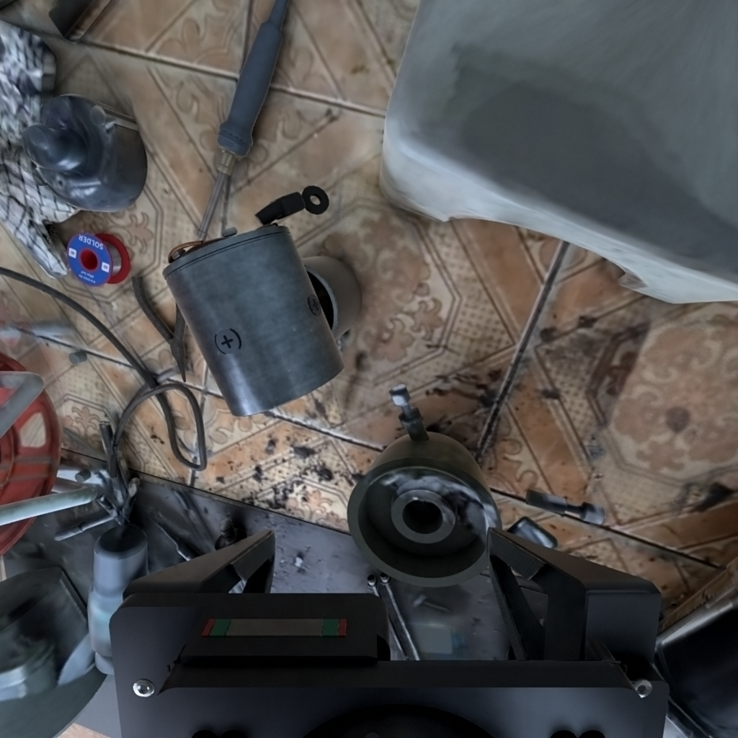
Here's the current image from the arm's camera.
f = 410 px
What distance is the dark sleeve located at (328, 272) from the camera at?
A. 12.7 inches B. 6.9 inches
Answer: A
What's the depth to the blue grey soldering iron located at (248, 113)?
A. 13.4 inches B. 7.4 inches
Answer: A
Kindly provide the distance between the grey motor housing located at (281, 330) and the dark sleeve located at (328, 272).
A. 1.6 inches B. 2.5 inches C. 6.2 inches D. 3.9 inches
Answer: D
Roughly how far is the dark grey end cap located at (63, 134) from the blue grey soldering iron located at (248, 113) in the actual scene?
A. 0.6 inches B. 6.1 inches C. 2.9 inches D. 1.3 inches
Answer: B
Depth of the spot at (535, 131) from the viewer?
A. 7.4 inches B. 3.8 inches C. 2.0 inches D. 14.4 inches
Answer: A
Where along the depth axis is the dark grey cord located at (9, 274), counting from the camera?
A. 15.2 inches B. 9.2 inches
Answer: A
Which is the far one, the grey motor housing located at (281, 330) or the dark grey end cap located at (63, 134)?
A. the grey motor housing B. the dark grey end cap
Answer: B
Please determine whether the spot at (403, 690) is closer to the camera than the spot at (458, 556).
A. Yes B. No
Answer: A
